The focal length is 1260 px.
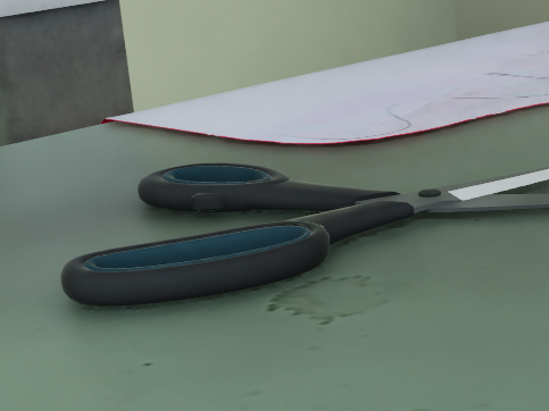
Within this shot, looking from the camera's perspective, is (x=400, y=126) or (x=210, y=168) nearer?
(x=210, y=168)

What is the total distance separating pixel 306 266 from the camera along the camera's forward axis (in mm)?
386

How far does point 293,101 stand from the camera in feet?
2.276

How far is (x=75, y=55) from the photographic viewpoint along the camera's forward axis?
77.3cm

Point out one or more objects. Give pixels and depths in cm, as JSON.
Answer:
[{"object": "black handled scissors", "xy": [249, 265], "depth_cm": 37.4}]

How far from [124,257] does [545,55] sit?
0.434m

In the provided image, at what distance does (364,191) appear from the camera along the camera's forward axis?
1.498 feet

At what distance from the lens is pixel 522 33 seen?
868 millimetres

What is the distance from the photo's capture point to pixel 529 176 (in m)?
0.461

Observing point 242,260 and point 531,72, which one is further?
point 531,72

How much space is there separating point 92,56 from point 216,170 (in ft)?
0.980

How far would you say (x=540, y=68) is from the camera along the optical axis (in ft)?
2.331

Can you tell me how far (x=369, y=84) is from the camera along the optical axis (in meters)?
0.723

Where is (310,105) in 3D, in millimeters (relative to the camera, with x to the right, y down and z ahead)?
(19, -54, 677)

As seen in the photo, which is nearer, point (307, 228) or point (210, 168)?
point (307, 228)

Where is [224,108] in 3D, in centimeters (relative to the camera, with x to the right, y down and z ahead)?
(-2.8, -5.4, 69.6)

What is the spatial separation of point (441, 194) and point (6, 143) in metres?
0.383

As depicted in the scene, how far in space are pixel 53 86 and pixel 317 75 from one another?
0.530ft
